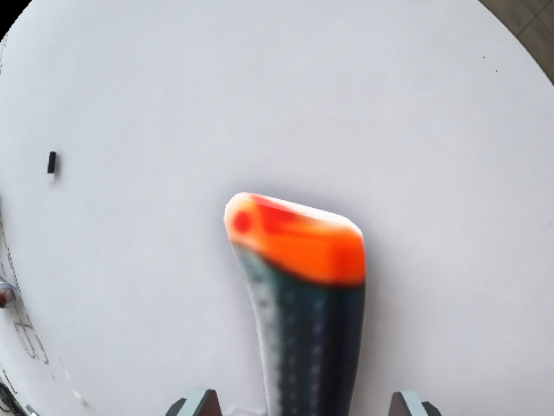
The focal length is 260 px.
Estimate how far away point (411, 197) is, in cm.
9.7
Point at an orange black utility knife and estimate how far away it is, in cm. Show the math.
Position in the image: (312, 369)
Opposite edges: (257, 345), (363, 323)
Size in the image = sqrt((363 - 257)^2 + (345 - 323)^2) = 108 px
Real size: about 3.7 cm
Depth = focal length * real size / size in the image = 260 * 3.7 / 108 = 8.9 cm
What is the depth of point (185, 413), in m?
0.062
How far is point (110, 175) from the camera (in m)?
0.094
